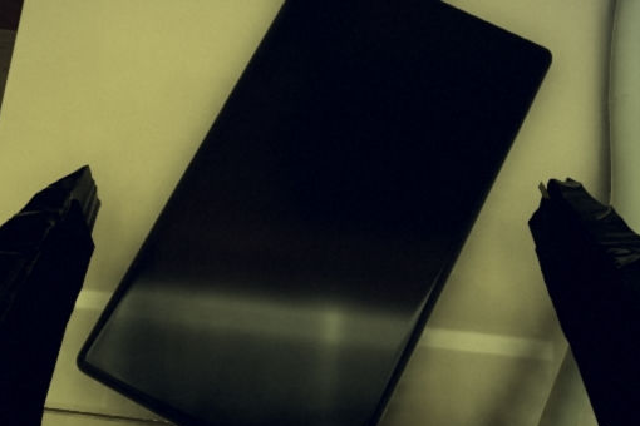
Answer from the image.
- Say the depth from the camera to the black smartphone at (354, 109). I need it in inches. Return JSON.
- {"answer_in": 5.5}
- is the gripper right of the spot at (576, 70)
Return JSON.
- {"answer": false}
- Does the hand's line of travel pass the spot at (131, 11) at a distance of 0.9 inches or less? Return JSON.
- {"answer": false}
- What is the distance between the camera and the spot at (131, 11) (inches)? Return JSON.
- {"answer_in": 6.1}
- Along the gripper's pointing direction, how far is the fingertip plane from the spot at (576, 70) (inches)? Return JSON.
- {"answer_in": 1.8}
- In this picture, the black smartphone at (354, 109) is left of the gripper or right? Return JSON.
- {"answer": "right"}
